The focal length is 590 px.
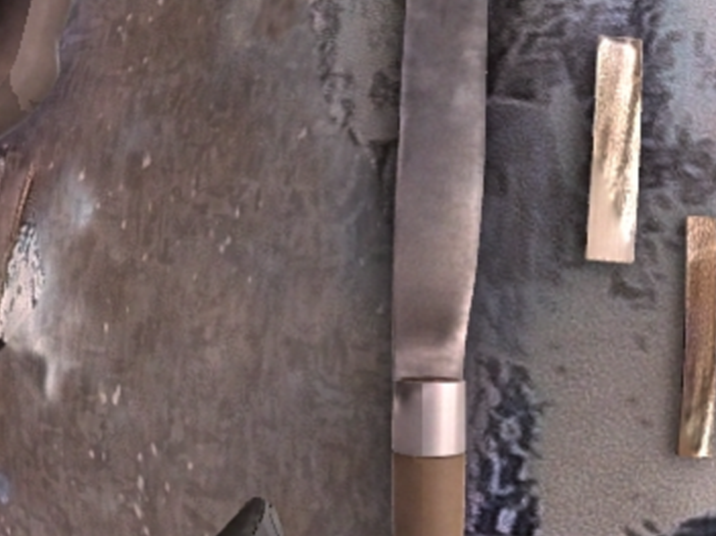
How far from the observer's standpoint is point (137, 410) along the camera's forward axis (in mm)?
305

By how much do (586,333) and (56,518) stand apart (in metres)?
0.325

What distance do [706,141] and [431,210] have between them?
0.140 meters

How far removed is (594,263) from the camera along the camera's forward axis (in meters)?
0.256

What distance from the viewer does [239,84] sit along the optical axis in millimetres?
308

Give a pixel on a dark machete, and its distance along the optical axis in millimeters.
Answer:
[421, 477], 233 millimeters

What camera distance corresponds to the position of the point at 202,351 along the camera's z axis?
298 mm

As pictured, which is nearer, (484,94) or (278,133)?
(484,94)

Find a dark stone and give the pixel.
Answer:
(17, 5)

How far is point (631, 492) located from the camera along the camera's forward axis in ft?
0.796

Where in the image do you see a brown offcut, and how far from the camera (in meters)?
(704, 320), 0.236 meters

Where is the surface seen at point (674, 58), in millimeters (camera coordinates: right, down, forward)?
(154, -109, 256)

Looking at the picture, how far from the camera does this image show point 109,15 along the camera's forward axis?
1.117 ft

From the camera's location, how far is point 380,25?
29.1 cm

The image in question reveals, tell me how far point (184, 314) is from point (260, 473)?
0.089 meters

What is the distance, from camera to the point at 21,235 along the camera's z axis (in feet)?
1.108

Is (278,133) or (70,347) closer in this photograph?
(278,133)

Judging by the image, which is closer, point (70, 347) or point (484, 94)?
point (484, 94)

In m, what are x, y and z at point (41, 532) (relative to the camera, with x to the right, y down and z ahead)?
(-0.208, 0.160, 0.318)

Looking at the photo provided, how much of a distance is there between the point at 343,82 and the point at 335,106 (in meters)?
0.014
